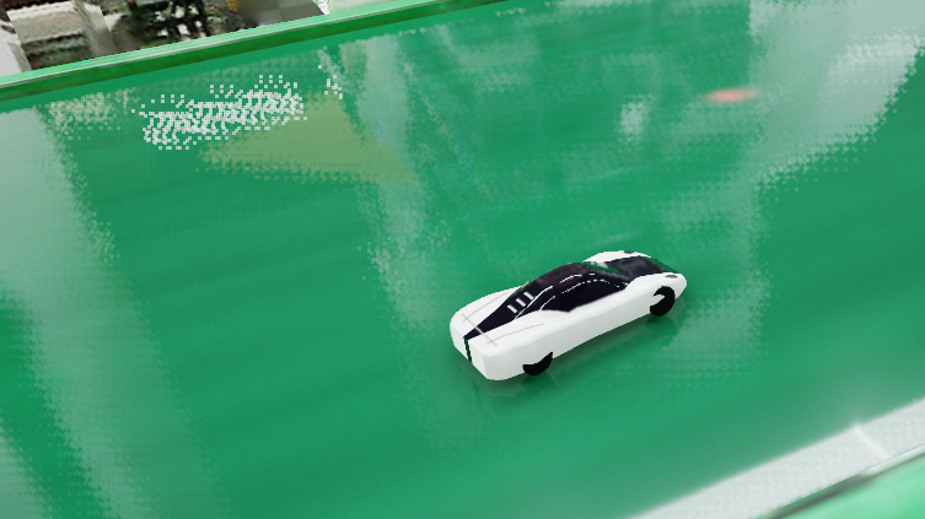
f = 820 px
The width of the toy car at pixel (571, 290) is 2.5 centimeters.
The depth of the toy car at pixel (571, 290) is 24.0 centimeters.
